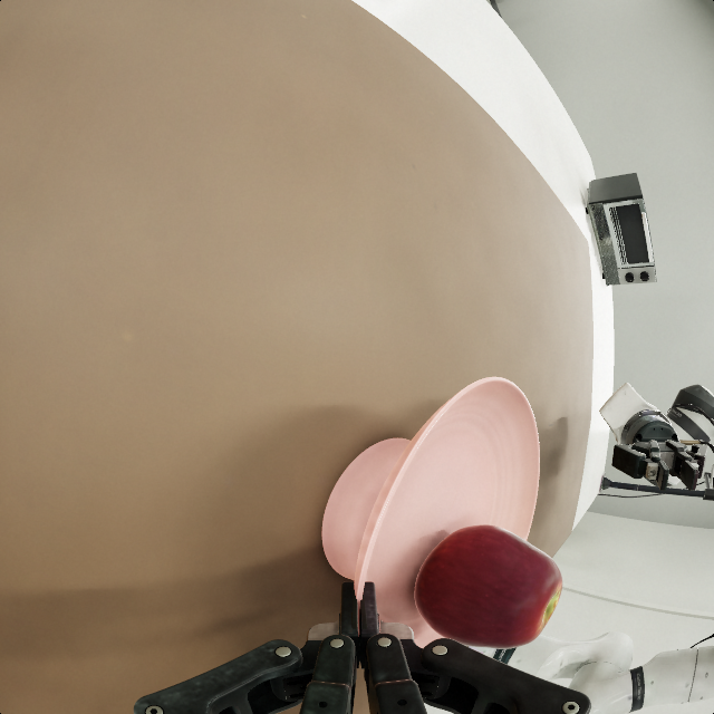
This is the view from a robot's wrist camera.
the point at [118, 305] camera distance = 14 centimeters
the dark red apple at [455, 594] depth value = 15 centimeters
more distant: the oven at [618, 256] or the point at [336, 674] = The oven at [618, 256]
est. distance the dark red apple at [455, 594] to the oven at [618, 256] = 108 centimeters
